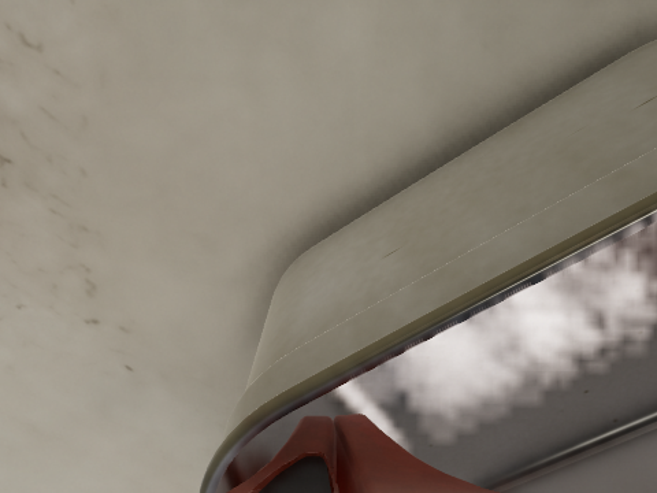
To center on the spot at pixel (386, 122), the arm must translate right.
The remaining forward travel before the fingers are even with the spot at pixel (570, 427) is 4.1 centimeters.
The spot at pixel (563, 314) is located 7.2 centimeters from the end effector's fingertips.
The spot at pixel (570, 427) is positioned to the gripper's right.
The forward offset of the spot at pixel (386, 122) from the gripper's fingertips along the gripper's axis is 0.5 centimeters.
